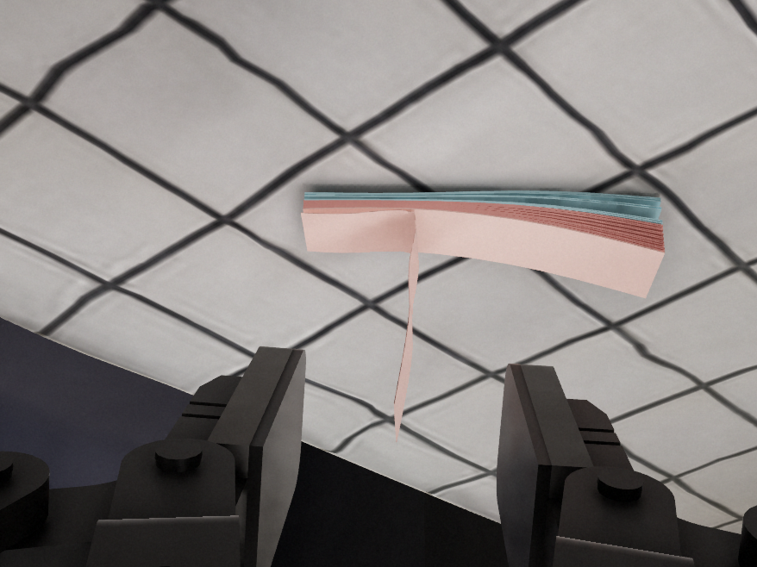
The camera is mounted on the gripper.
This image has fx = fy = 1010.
> Is the paper strips at 553,229 leftwards compared to the claw?
no
> Is the gripper lined up with the pink strip at 365,233 to within 7 millimeters?
no
> what in-plane offset gets the end effector aligned with the point at 474,77 in the wrist cam view
I need it in millimetres.
13 millimeters to the right, 49 millimeters up
> how much further does the gripper need to advance to be level with the pink strip at 365,233
I need it in millimetres.
69 millimeters
